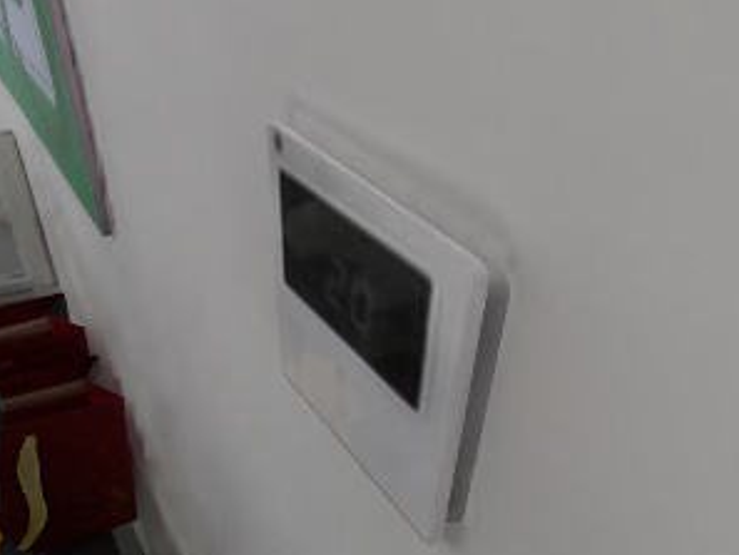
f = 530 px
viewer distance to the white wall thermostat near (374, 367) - 5.3 in.
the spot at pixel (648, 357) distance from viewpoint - 2.9 in.
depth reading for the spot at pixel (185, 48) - 8.4 in.
